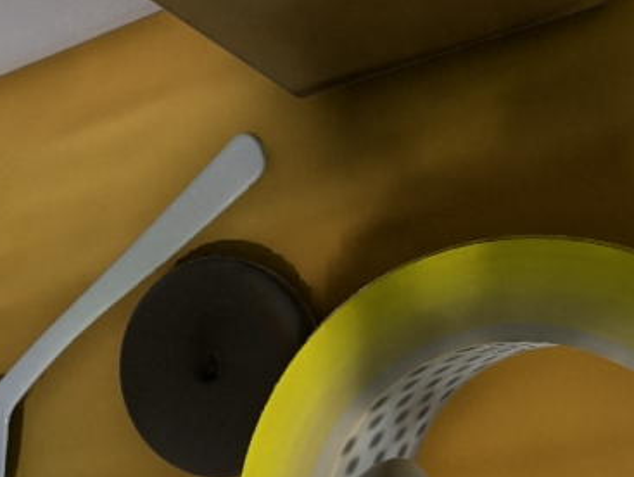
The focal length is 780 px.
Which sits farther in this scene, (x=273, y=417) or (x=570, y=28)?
(x=570, y=28)

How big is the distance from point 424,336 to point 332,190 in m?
0.07

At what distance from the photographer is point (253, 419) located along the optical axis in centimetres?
18.9

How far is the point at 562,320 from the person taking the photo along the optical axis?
123 millimetres

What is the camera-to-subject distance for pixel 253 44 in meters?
0.17

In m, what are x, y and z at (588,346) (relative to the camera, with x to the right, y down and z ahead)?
(0.044, 0.017, 0.121)

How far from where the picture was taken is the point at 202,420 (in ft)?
0.65

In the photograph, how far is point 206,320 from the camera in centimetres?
20.0

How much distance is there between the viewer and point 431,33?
0.18 meters

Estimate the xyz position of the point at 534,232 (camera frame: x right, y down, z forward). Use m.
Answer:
(0.050, -0.001, 0.175)

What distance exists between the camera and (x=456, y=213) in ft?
0.61

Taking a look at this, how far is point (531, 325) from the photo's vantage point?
126 millimetres

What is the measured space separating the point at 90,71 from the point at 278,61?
89mm

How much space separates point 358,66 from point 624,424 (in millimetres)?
104

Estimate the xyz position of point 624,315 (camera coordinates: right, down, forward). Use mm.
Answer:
(49, 12, 119)

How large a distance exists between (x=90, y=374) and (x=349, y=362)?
118mm

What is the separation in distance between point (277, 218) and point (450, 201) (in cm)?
4.8

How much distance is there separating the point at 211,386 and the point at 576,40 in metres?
0.12

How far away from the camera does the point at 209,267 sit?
0.662 feet
